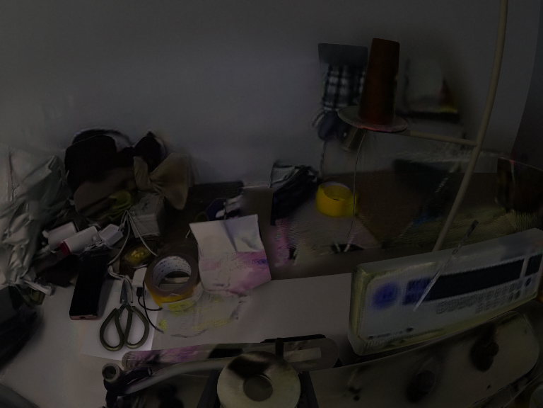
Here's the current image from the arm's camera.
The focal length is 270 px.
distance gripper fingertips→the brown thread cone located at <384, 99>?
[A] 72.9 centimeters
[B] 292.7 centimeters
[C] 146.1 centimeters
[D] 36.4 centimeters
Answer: D
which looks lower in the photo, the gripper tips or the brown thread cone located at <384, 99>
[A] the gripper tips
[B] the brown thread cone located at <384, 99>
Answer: A
